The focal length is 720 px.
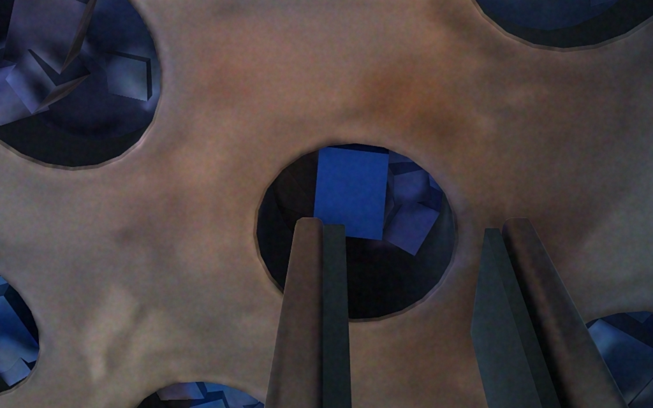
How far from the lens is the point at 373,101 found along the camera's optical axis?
111mm

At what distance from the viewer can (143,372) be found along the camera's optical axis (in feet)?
0.451

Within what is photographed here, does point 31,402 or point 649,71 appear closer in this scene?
point 649,71

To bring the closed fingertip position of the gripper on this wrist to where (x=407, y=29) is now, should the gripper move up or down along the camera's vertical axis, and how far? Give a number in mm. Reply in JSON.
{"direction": "up", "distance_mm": 37}

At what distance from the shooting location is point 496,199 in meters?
0.116

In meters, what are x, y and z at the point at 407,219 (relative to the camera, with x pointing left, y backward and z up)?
(-0.015, -0.131, -0.003)

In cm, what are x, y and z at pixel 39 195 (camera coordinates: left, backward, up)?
(4.9, -12.2, 0.1)

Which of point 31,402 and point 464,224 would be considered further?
point 31,402

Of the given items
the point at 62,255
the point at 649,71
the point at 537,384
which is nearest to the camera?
the point at 537,384

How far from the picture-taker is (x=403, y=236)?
5.20 inches

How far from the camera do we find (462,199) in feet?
0.382

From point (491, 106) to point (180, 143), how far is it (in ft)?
0.162

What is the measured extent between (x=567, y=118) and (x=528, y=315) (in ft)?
0.118

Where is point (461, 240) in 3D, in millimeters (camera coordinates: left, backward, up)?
(-22, -120, -6)

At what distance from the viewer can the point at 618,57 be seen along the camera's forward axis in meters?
0.105

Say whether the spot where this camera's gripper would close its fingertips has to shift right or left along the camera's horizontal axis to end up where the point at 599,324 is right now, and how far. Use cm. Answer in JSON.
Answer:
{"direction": "right", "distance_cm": 3.6}

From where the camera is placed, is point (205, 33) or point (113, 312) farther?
point (113, 312)

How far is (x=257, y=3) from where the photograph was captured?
0.346 ft

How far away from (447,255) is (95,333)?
0.218 feet

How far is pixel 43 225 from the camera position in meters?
0.125

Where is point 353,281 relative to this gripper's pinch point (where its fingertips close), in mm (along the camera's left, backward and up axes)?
(7, -30, -4)

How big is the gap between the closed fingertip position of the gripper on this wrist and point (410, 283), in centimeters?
2.3

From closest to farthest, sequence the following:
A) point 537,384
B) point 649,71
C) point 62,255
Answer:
1. point 537,384
2. point 649,71
3. point 62,255

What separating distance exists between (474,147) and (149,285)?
6.2 centimetres

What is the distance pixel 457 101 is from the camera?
0.109 meters

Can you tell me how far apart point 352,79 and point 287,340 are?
45 millimetres

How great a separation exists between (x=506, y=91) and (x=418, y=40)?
0.051 feet
